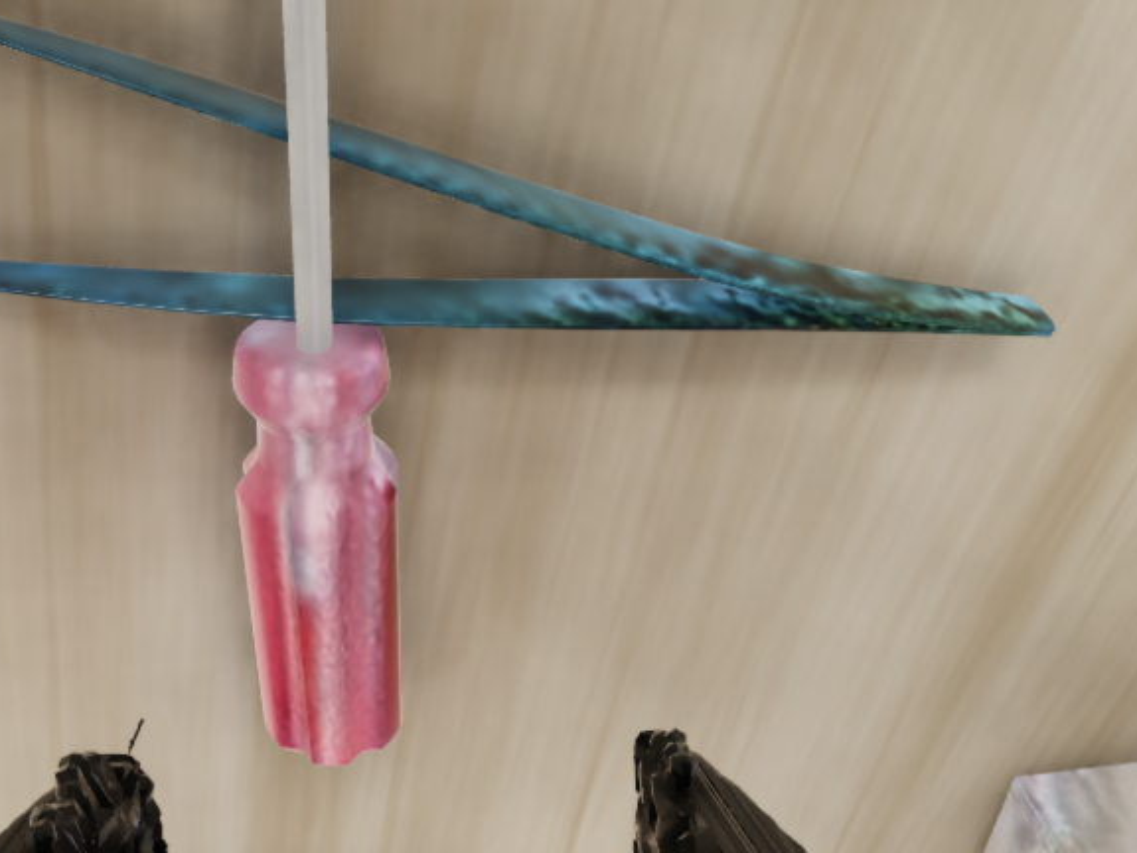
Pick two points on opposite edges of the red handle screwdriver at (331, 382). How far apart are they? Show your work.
Physical span ~ 1.3 cm
Edge pixels: (233, 384), (388, 381)
Apparent span = sqrt((388 - 233)**2 + (384 - 381)**2) = 155 px
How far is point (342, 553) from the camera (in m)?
0.122
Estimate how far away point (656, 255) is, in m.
0.117
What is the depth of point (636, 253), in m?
0.116
